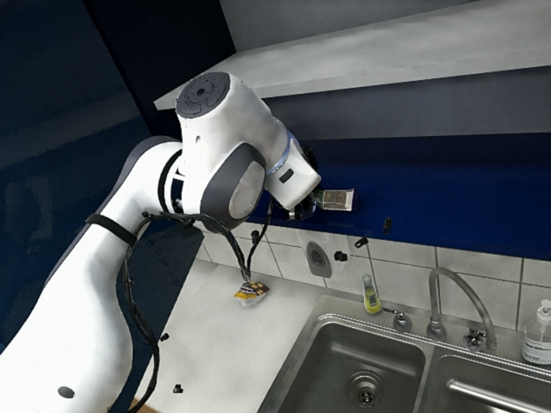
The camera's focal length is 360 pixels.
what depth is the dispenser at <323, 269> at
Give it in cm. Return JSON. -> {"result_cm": 115.2}
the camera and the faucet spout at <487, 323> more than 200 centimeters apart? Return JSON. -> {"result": false}
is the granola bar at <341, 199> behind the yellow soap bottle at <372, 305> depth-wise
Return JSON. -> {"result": false}
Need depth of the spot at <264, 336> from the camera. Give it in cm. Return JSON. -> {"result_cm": 129.9}
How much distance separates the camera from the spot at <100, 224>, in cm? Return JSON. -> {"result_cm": 42.2}
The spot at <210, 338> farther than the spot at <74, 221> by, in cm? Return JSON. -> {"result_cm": 84.9}
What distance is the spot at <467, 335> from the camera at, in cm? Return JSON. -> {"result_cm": 104.1}
